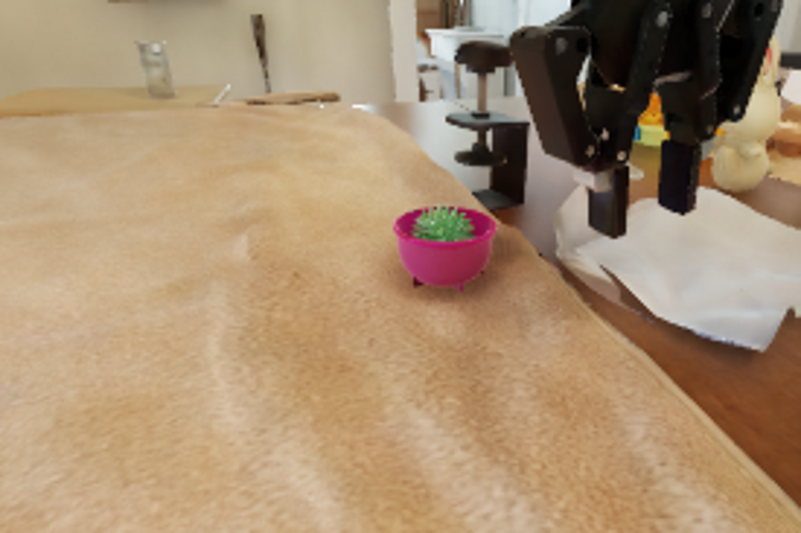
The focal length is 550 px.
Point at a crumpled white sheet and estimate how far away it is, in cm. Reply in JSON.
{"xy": [694, 269], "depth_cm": 33.4}
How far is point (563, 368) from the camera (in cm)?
24.5
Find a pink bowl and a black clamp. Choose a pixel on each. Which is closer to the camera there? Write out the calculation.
Pink bowl: at (420, 260), depth ≈ 30.2 cm
Black clamp: at (508, 149), depth ≈ 45.7 cm
Comparison: 30.2 < 45.7
Closer: pink bowl
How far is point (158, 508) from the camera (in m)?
0.178
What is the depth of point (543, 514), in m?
0.172
